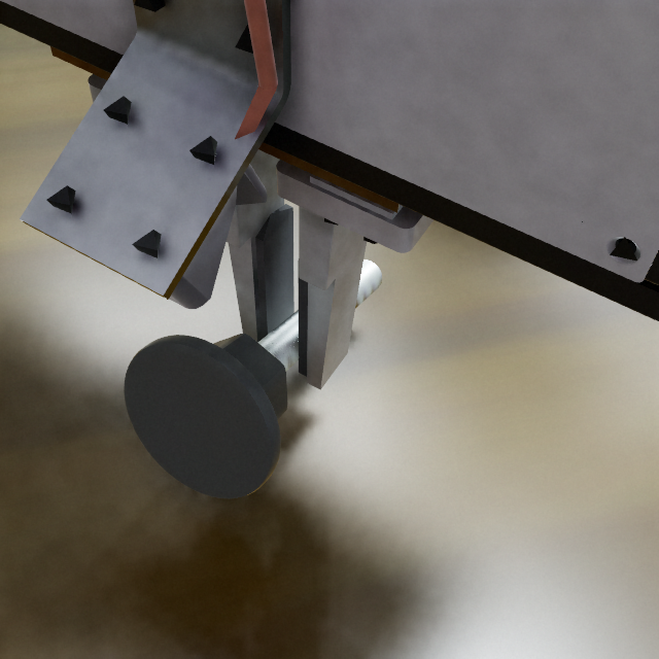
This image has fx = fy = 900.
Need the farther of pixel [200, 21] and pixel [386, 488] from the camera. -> Pixel [386, 488]
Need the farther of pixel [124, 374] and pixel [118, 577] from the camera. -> Pixel [124, 374]
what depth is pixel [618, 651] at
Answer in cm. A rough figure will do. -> 21 centimetres
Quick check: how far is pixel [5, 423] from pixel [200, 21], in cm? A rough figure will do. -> 14 centimetres
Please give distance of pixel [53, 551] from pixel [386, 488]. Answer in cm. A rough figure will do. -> 8 centimetres
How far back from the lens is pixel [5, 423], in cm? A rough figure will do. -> 24 centimetres
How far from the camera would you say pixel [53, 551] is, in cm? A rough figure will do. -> 21 centimetres
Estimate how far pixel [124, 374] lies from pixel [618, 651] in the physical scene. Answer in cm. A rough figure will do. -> 15 centimetres
